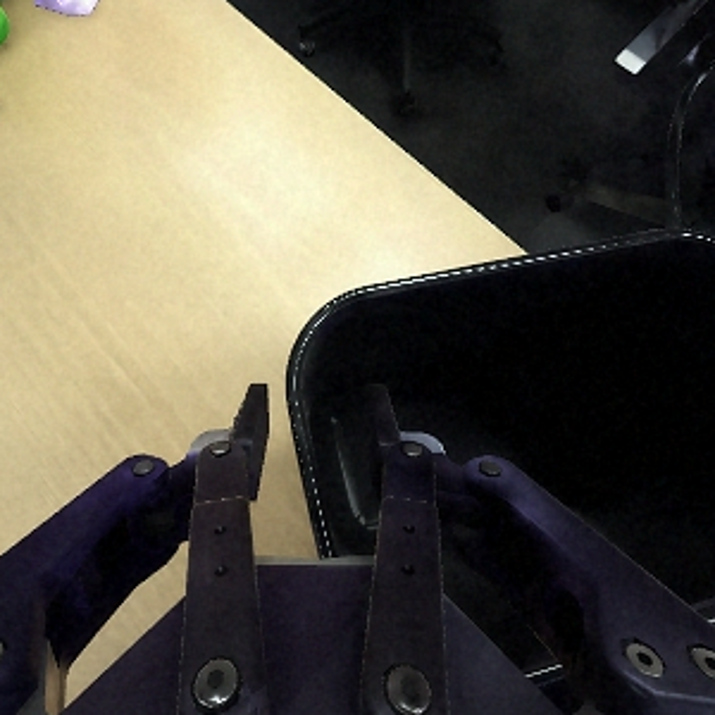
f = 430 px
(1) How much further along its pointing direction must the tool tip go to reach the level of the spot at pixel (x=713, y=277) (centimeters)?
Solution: Still 3.4 cm.
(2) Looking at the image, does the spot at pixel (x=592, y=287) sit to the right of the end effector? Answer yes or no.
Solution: Yes.
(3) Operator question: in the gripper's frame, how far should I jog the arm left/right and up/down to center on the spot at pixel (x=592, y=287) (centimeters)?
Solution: Move the gripper 13.3 cm right and 2.9 cm up.
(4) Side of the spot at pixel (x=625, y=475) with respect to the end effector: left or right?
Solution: The answer is right.
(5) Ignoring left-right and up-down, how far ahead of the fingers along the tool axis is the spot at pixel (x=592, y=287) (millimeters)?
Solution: Still 62 mm.
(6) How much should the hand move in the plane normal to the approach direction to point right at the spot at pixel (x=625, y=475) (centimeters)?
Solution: The sideways and vertical offset from the gripper's axis to the spot at pixel (x=625, y=475) is 17.4 cm right and 8.1 cm down.
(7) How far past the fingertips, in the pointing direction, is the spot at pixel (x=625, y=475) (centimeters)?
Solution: The spot at pixel (x=625, y=475) is 5.9 cm ahead.
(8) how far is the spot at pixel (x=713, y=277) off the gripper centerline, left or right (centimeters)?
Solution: Looks like 16.4 cm right.
